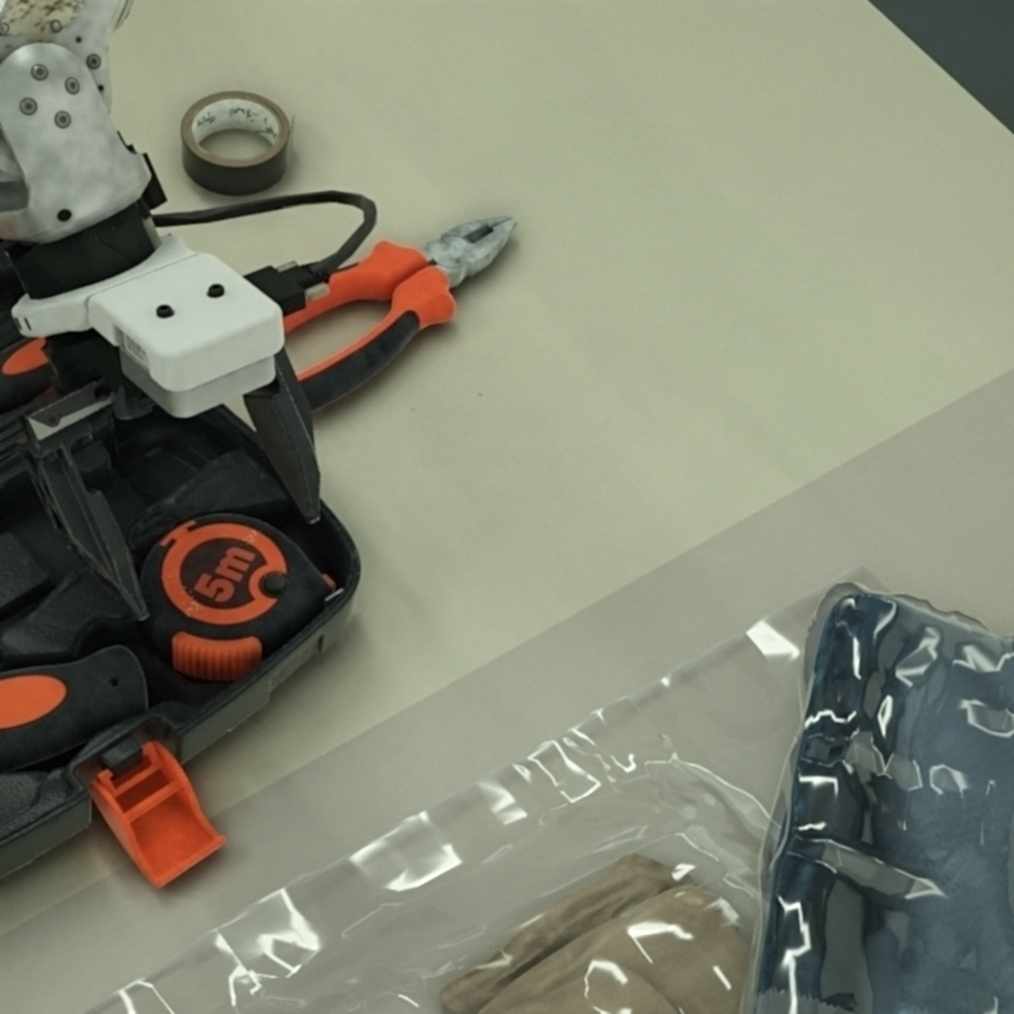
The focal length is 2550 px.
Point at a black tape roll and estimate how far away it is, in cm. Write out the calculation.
Position in the image: (245, 184)
Edge pixels: (181, 143), (292, 143)
Size in the image = 292 - 181 = 111 px
Real size ≈ 4.8 cm
Distance from the camera = focal length * real size / size in the image = 2550 * 4.8 / 111 = 110.3 cm
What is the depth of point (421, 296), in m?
1.05
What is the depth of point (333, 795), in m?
0.93
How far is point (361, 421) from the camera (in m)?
1.03
